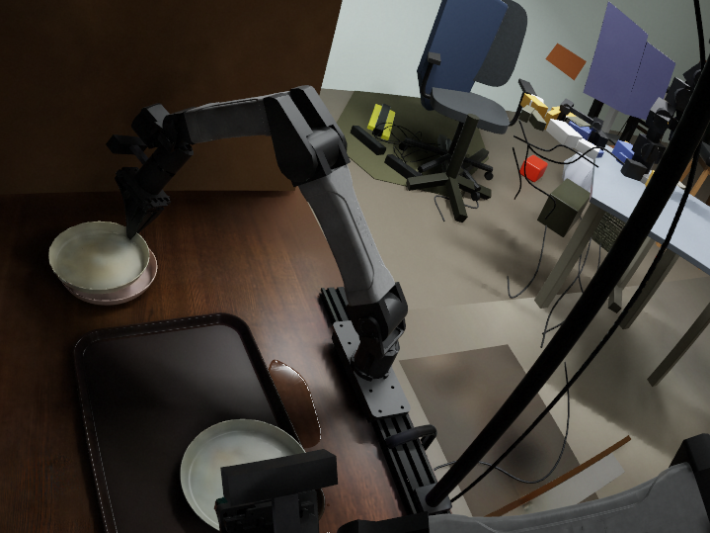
What's the as-the-crow-flies distance from the black cable seen at (673, 223) to the spot at pixel (41, 113)? About 41.7 inches.
How far off is the black cable seen at (673, 223) from whoever took this picture? About 16.7 inches.
Please identify which of the spot at pixel (142, 254) and the spot at pixel (17, 361) is nearest the camera. The spot at pixel (17, 361).
Are the camera and the spot at pixel (40, 225) separated by more than 20 inches? Yes or no? Yes.
Let me know the depth of the spot at pixel (219, 222). About 44.0 inches.
What's the depth of the spot at pixel (84, 130) in this frame? About 38.2 inches.
Quick one: depth of the spot at pixel (41, 113)? About 35.7 inches.
Along the viewing direction, how far away is the spot at pixel (99, 25)? About 33.0 inches.
